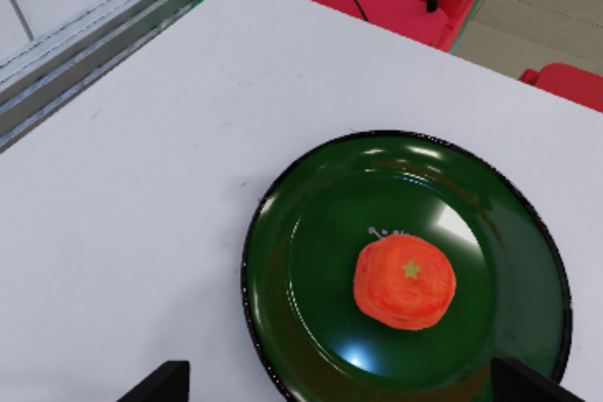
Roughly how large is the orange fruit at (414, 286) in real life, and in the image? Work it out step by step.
Actual size ≈ 6.5 cm
Edges: (358, 258), (449, 304)
Size in pixels = √((449 - 358)² + (304 - 258)²) = 102 px
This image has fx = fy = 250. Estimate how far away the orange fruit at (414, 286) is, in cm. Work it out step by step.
Distance = focal length · actual size / size in pixels = 250 · 6.5 / 102 = 15.9 cm
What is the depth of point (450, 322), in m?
0.183
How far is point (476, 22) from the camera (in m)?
1.158
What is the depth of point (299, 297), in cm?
19.0
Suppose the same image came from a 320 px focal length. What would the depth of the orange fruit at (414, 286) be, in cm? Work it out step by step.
Distance = focal length · actual size / size in pixels = 320 · 6.5 / 102 = 20.4 cm
